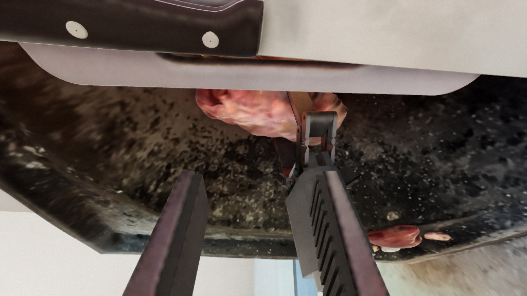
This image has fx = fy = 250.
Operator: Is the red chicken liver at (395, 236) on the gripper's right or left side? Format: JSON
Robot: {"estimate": "right"}
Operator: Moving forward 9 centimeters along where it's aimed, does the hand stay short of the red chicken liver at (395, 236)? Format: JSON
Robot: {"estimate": true}
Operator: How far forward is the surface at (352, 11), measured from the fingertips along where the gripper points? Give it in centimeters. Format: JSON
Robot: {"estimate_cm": 3.4}
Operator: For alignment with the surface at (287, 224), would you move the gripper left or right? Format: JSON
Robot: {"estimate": "right"}
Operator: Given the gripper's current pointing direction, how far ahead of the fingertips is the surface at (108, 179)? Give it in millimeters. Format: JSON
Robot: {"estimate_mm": 119}
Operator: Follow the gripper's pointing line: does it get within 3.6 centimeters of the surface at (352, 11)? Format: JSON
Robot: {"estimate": false}
